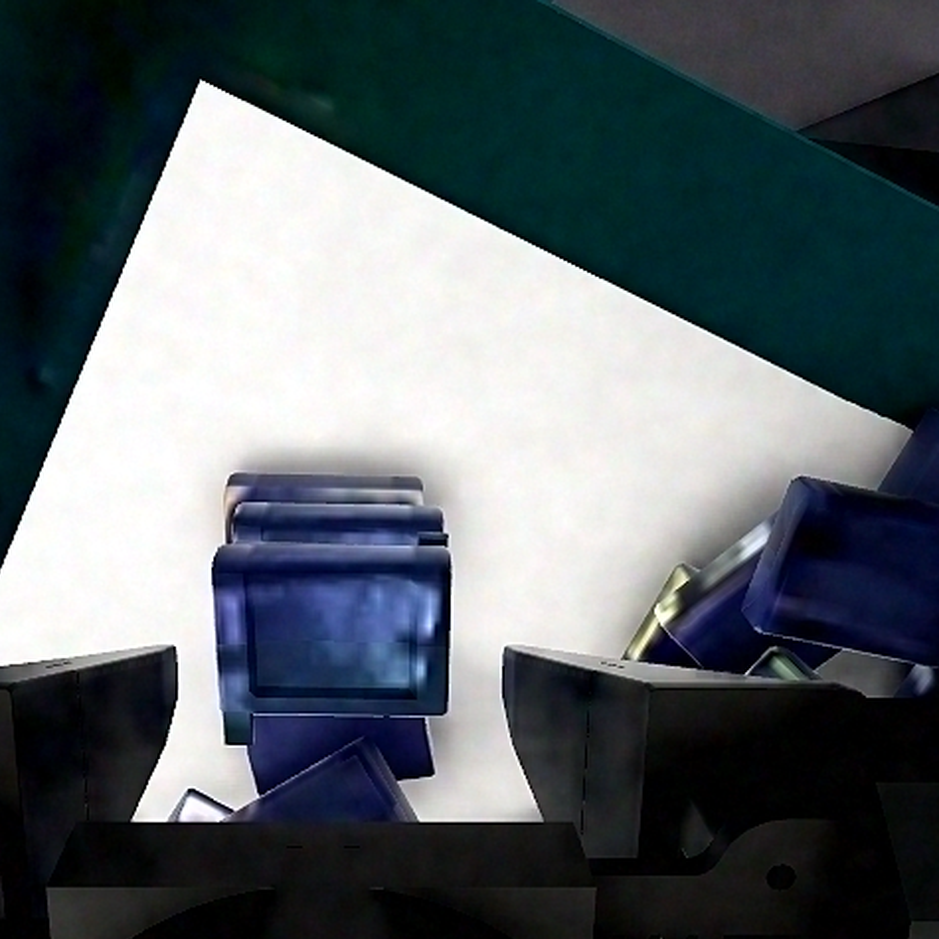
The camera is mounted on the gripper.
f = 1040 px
pixel column 127, row 208 lateral side relative to the gripper ... left
pixel column 781, row 564 camera distance ... 0.216 m
gripper-frame vertical shift to pixel column 781, row 564 ... up by 0.013 m
sideways and up-down fingertip shift to pixel column 368, row 390 ... right by 0.006 m, then up by 0.043 m
required lateral move for pixel column 781, row 564 ... right
pixel column 127, row 208 depth from viewpoint ... 0.235 m
pixel column 127, row 208 above/below tool axis (wrist cam) ... up by 0.085 m
